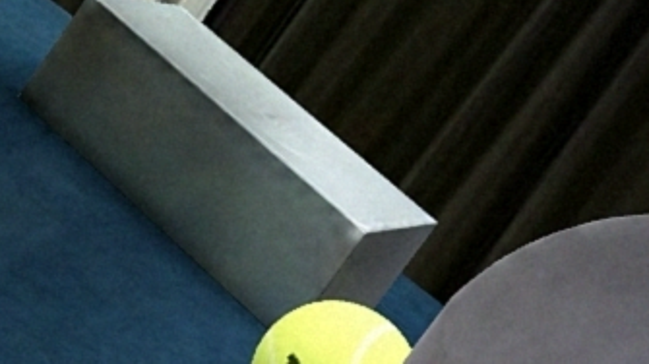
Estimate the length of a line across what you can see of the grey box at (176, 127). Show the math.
True span ≈ 19.9 cm
Endpoints: (62, 31), (380, 299)
Span in pixels = √((380 − 62)² + (299 − 31)²) = 416 px
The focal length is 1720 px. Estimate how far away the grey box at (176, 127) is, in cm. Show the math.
Distance from the camera = focal length × true span ÷ span in pixels = 1720 × 19.9 ÷ 416 = 82.3 cm
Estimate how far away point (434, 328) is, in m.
0.210
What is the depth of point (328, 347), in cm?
64.0
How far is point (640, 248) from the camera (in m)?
0.199
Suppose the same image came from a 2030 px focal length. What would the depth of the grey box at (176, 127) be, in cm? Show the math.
Distance from the camera = focal length × true span ÷ span in pixels = 2030 × 19.9 ÷ 416 = 97.1 cm
